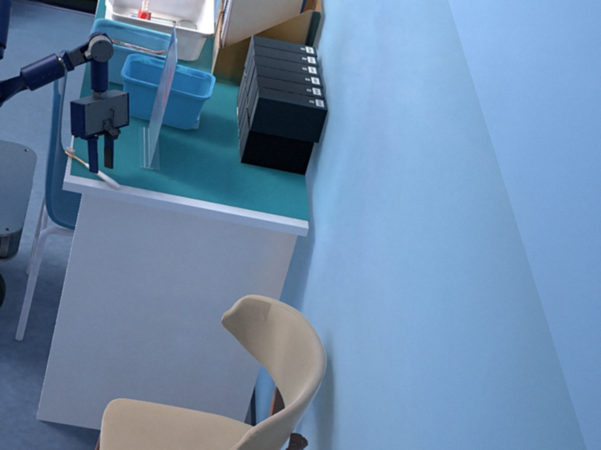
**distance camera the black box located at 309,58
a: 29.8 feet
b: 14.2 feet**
b: 14.2 feet

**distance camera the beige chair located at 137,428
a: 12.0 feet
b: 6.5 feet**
a: 12.0 feet

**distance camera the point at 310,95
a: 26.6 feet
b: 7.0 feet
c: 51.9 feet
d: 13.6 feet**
d: 13.6 feet

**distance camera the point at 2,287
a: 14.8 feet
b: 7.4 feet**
a: 14.8 feet

